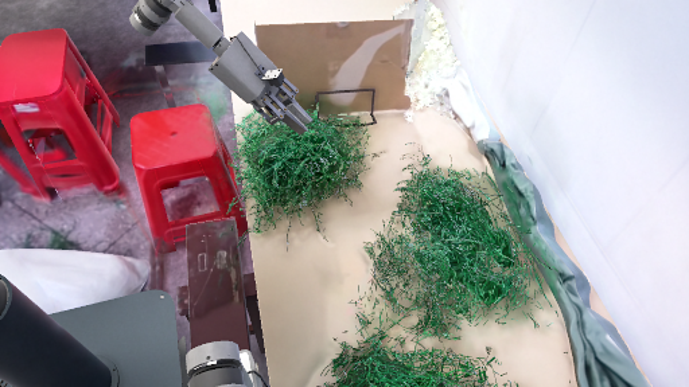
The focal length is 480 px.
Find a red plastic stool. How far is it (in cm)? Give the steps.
Location: (55, 69)
Edge pixels: (13, 33), (102, 194)
Span in pixels = √((102 - 13)² + (194 - 33)²) = 184 px
Real span ≈ 72.3 cm
Distance from the camera = focal length × real span / span in pixels = 480 × 72.3 / 184 = 188.6 cm
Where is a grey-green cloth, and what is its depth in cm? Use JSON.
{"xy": [599, 370], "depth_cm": 86.4}
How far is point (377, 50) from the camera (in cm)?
116.9
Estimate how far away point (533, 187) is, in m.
1.103
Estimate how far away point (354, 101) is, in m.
1.291
